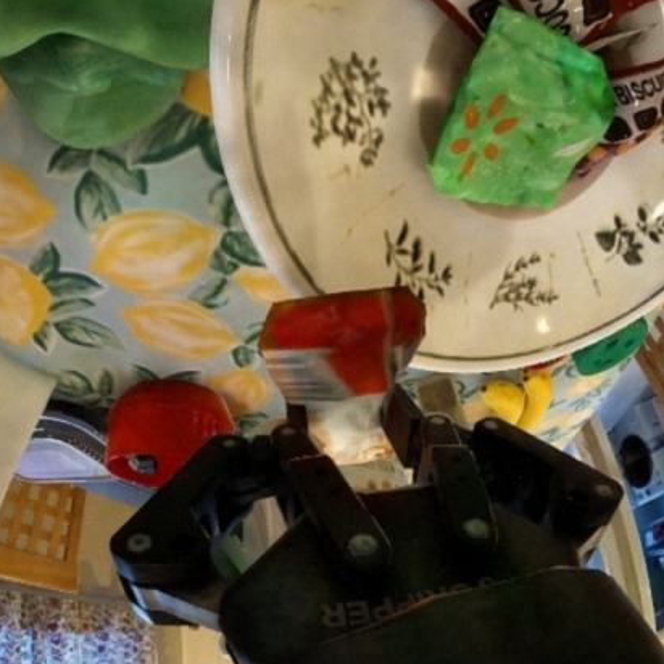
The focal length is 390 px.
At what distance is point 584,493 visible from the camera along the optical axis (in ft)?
0.29

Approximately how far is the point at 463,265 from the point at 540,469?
6.29 inches

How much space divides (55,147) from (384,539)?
0.21 metres

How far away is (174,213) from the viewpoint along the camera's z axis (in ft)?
0.65

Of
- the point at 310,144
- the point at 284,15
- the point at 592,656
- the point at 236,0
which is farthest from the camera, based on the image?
the point at 310,144

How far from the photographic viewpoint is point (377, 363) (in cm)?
12.7

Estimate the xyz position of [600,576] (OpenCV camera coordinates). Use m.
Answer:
(0.041, 0.035, 0.041)

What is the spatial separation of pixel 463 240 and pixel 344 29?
0.15 m

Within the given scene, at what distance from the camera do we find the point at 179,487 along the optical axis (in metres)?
0.09

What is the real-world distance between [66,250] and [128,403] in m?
0.15

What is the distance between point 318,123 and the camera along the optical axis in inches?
5.69

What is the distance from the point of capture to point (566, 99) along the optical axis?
5.10 inches

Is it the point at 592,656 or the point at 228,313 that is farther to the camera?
the point at 228,313

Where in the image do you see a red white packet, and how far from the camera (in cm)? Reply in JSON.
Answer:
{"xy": [331, 352], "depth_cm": 12.4}

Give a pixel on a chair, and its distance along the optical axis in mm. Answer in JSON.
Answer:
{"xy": [33, 564], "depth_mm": 625}

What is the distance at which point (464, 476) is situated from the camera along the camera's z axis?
0.09 meters

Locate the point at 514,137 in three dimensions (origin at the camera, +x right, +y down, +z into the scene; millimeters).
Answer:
(86, -88, 153)

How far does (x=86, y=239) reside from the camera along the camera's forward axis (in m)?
0.20

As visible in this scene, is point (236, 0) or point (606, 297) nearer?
point (236, 0)
